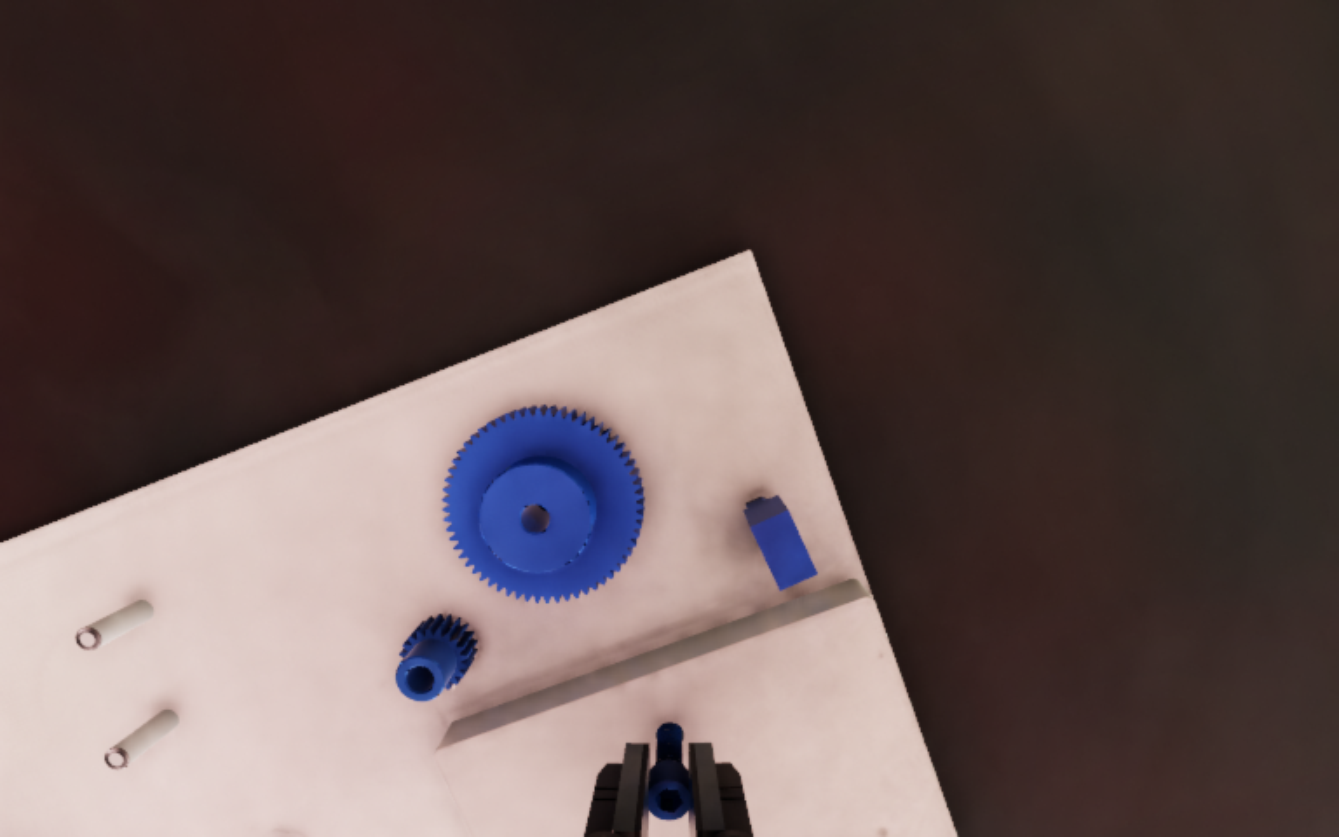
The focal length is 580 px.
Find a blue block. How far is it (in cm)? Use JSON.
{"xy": [790, 562], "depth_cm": 16.4}
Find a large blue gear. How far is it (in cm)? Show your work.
Position in the image: (577, 515)
Edge pixels: (454, 540), (637, 467)
Apparent size = sqrt((637 - 454)^2 + (540 - 467)^2) = 197 px
True size ≈ 6.2 cm
Distance = focal length * true size / apparent size = 580 * 6.2 / 197 = 18.3 cm
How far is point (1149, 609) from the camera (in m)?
0.201
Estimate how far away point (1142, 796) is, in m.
0.212
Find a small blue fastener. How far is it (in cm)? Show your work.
Position in the image: (668, 794)
Edge pixels: (669, 721), (669, 821)
Apparent size = 821 - 721 = 100 px
True size ≈ 2.8 cm
Distance = focal length * true size / apparent size = 580 * 2.8 / 100 = 16.2 cm
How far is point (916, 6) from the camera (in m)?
0.174
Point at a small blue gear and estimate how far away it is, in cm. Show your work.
Position in the image: (428, 658)
Edge pixels: (408, 638), (461, 678)
Apparent size = sqrt((461 - 408)^2 + (678 - 638)^2) = 66 px
True size ≈ 2.1 cm
Distance = focal length * true size / apparent size = 580 * 2.1 / 66 = 18.5 cm
